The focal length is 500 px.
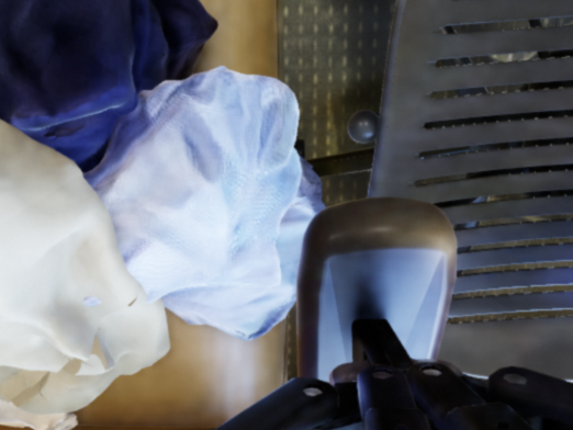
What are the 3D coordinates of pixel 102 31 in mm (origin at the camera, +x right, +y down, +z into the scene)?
(-122, -121, 331)

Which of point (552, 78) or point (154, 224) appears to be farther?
point (552, 78)

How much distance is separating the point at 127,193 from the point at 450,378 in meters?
0.335

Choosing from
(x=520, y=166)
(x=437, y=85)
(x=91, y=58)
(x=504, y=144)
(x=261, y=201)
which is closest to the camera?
(x=91, y=58)

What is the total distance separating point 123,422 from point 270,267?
0.295 metres

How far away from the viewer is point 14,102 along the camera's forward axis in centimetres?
34.5

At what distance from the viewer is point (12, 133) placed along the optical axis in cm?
33.7

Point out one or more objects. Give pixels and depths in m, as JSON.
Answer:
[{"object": "black office chair", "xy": [562, 92], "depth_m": 0.462}, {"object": "light blue cloth", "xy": [215, 137], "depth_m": 0.393}]

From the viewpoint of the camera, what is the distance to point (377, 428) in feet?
0.304

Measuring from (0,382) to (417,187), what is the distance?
43.7 cm

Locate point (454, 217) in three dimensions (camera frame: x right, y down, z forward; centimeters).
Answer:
(16.2, 0.3, 49.0)

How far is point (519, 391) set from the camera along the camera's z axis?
0.367 feet

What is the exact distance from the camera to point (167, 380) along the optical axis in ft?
1.792

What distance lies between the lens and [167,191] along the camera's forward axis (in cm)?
40.1

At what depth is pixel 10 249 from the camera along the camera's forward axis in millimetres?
296

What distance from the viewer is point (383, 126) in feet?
1.432

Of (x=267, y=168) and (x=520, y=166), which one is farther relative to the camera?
(x=520, y=166)

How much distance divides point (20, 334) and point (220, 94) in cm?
24.2
